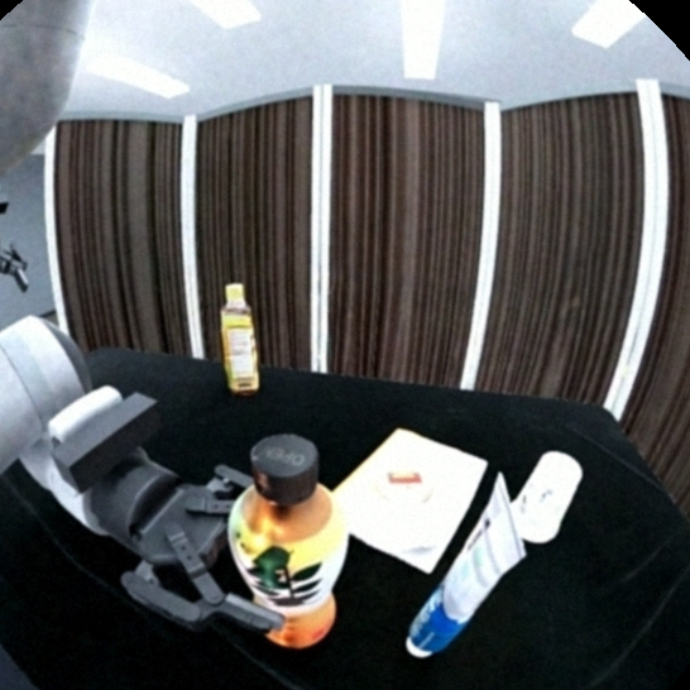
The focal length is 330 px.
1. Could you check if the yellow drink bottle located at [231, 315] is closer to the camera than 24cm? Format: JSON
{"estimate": false}
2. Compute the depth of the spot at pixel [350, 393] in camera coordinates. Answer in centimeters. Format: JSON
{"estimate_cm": 62.3}
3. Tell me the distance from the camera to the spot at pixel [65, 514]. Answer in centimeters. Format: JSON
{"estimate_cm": 26.5}
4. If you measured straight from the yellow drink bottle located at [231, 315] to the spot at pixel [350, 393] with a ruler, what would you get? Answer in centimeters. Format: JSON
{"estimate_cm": 26.6}
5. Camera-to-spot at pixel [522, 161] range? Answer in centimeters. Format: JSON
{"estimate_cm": 73.0}
